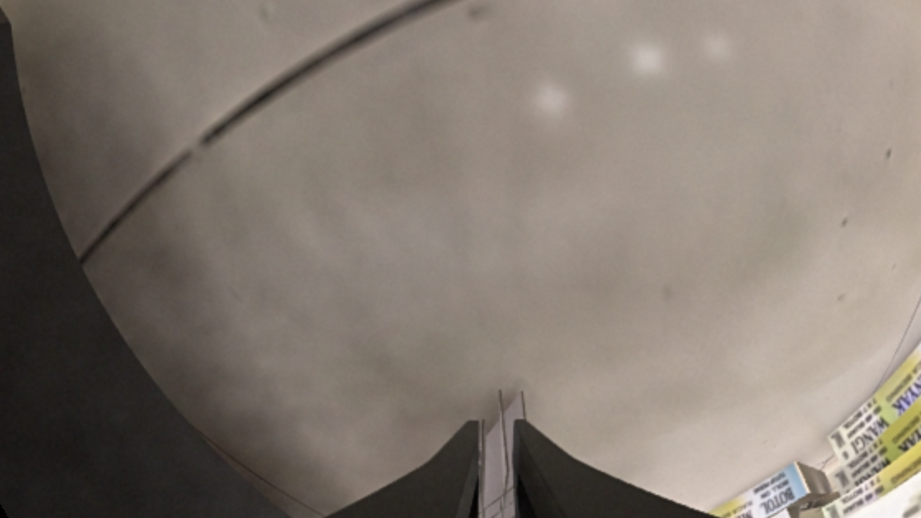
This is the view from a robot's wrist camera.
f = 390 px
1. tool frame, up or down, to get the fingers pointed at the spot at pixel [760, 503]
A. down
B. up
A
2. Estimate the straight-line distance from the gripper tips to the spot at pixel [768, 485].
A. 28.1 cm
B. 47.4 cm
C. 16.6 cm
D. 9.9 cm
A
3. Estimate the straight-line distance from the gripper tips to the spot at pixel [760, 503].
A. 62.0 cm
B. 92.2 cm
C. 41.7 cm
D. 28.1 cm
D
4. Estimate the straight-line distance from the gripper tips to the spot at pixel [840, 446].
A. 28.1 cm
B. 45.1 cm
A
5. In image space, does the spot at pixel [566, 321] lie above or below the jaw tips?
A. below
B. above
B
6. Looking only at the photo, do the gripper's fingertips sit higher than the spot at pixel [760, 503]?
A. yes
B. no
A
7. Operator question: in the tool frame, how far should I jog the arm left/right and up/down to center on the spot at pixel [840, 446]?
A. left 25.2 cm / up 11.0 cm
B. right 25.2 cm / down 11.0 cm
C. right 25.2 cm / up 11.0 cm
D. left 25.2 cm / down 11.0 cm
B
